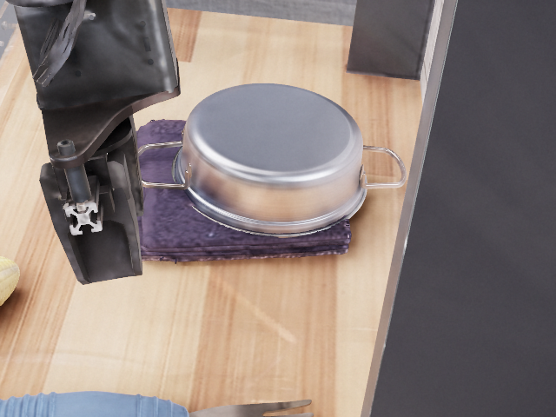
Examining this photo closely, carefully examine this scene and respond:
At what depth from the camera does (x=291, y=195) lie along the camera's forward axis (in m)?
0.513

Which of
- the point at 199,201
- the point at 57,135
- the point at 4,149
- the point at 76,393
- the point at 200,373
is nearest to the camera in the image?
the point at 57,135

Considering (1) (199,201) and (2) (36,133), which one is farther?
(2) (36,133)

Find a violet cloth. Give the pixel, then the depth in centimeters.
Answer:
(174, 230), 51.6 centimeters

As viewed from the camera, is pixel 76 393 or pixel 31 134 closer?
pixel 76 393

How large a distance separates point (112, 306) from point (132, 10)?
0.175 m

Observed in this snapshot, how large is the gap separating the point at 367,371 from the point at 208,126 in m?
0.144

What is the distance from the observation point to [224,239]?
1.692 feet

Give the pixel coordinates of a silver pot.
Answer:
[273,159]

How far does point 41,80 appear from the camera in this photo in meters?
0.336

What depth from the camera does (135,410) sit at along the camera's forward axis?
1.401 ft

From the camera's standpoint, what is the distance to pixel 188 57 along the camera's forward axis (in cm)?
66.3

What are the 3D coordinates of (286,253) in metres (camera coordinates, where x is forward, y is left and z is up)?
(0.525, -0.004, -0.021)

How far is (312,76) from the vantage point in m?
0.660

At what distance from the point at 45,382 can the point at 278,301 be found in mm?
111

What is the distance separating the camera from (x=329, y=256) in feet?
1.739

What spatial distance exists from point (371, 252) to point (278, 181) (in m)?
0.062

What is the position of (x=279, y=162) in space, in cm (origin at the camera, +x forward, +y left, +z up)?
(51.7, -0.1, 2.1)

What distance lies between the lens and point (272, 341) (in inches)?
18.95
